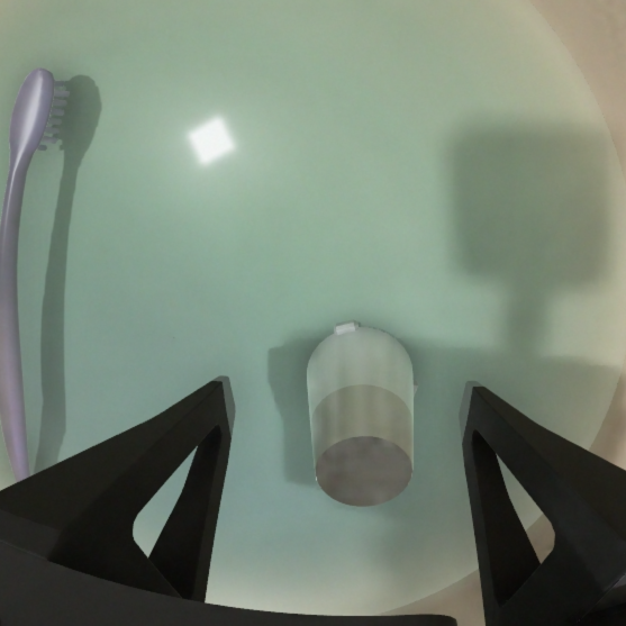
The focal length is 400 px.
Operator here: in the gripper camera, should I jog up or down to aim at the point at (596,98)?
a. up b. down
a
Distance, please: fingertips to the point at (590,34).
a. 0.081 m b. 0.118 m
b
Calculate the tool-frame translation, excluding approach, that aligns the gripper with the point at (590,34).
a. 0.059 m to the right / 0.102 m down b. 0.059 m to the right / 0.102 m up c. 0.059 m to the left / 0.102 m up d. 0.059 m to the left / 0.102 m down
b
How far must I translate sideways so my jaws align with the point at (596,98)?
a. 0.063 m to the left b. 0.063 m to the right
b
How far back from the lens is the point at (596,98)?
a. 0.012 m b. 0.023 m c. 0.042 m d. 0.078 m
d
